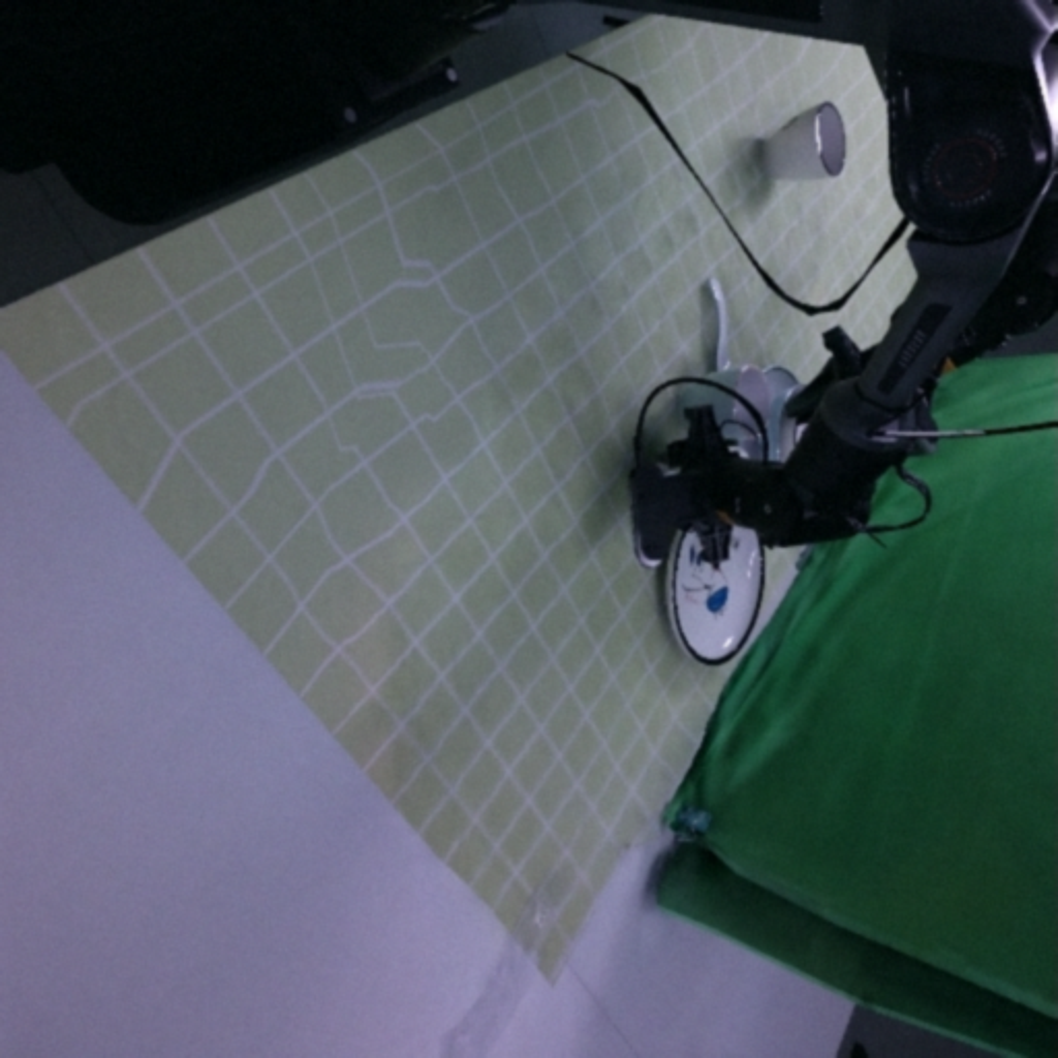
The white cup at pixel [811, 153] has a width of 9 centimetres.
